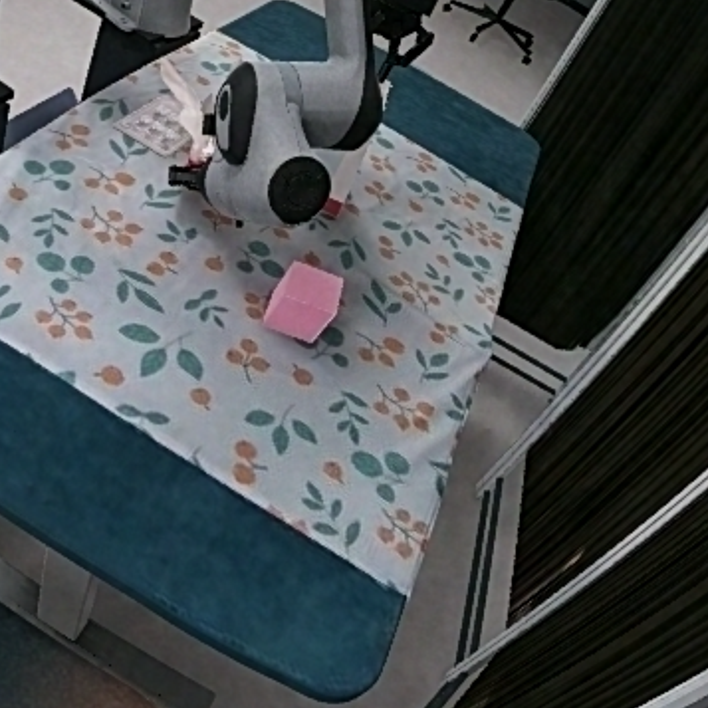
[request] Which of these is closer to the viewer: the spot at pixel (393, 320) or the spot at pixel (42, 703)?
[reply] spot at pixel (42, 703)
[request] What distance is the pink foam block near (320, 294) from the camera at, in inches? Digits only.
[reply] 36.3
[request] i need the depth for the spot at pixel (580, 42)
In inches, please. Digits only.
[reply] 63.1
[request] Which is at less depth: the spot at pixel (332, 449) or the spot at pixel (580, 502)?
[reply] spot at pixel (332, 449)
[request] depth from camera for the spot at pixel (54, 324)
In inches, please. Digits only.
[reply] 31.9
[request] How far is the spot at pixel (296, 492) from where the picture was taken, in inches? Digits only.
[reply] 31.5
